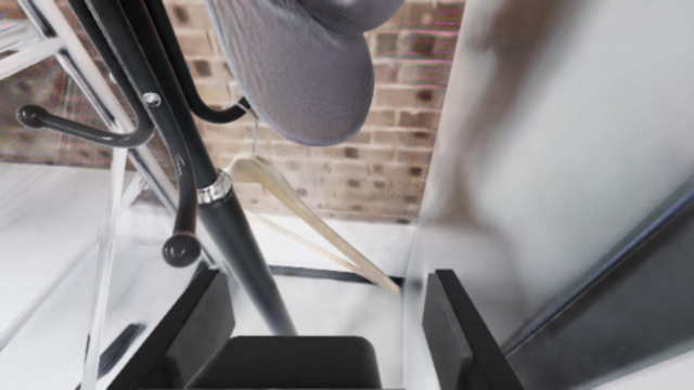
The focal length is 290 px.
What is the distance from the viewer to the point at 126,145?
284 mm

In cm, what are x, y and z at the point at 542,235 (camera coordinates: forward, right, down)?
(21.7, 14.4, 3.0)

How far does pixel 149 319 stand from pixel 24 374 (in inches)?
14.31

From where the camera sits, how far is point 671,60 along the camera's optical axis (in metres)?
0.127

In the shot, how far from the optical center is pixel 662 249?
0.125 meters

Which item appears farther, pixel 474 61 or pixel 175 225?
pixel 474 61

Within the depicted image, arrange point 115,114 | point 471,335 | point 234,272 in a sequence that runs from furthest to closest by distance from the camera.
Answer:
point 115,114 > point 234,272 > point 471,335

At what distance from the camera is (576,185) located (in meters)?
0.183

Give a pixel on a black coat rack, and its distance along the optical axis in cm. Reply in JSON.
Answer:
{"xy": [154, 47], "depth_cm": 21.0}

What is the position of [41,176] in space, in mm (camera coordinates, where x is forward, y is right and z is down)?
(918, -953, -59)

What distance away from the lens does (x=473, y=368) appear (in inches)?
3.13

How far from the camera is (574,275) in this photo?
17.9 centimetres

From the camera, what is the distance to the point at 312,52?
147 millimetres

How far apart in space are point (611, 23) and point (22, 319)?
3.265 ft

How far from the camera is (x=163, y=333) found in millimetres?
85

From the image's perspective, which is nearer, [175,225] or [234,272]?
[175,225]

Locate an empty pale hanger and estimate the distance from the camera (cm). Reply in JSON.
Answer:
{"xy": [253, 169], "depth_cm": 38.0}

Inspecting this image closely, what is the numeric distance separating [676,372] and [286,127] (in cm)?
21.9

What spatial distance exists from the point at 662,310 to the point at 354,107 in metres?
0.187
